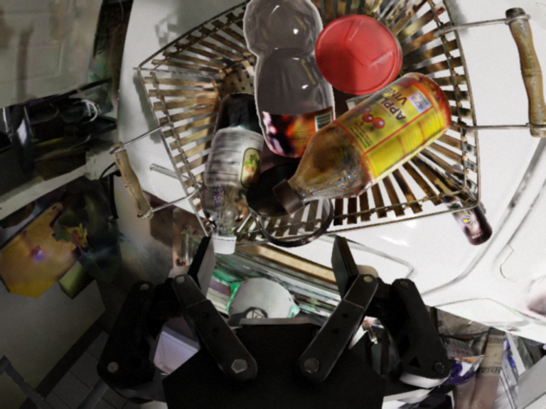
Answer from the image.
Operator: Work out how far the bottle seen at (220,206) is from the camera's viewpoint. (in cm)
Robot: Approx. 27.6 centimeters
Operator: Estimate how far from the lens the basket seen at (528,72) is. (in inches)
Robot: Approx. 4.3 inches
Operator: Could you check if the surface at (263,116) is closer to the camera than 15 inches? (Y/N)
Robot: Y
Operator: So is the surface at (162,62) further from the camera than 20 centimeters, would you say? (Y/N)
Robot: Y
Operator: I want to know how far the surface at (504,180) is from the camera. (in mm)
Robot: Approx. 266 millimeters
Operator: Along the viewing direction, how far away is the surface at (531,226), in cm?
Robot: Approx. 25.8 centimeters
